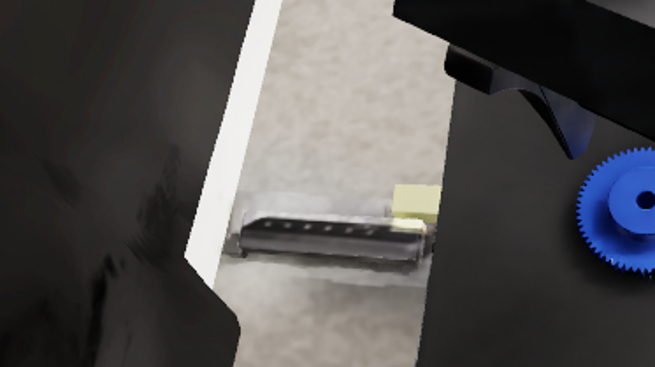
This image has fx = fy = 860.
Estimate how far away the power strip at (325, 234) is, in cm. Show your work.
Actual size: about 7.8 cm
Edge pixels: (324, 258), (326, 214)
Size in the image = sqrt((326 - 324)^2 + (258 - 214)^2) = 44 px
Distance from the camera = focal length * actual size / size in the image = 860 * 7.8 / 44 = 152.5 cm
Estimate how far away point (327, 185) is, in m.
1.572
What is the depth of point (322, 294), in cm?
149.6
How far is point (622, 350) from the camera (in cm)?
39.1
